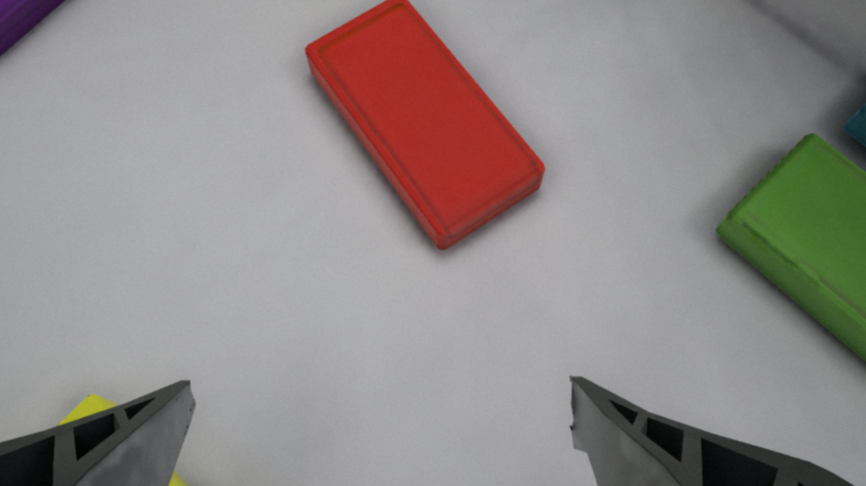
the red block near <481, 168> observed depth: 18.8 centimetres
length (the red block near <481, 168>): 6.3 centimetres
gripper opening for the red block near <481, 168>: 3.1 centimetres
